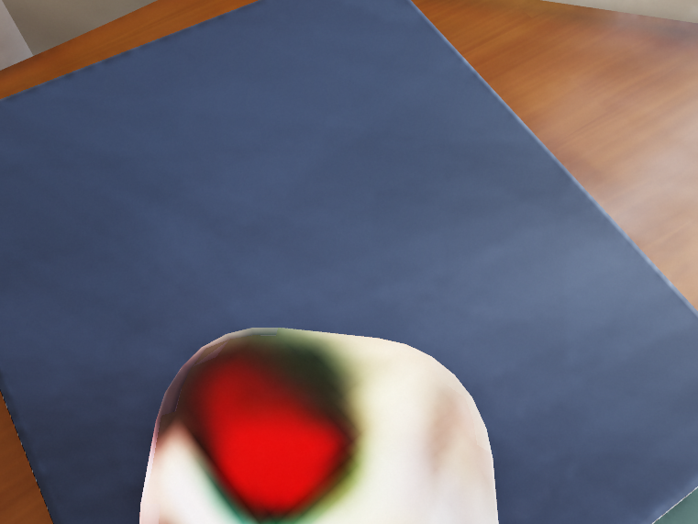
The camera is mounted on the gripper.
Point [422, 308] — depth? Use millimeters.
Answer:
152mm
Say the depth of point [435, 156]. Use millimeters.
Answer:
175mm
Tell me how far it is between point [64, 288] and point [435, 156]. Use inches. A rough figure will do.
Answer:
4in
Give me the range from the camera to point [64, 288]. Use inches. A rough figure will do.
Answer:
6in
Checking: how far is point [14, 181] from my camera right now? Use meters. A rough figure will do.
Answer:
0.16m
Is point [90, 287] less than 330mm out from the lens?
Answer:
yep
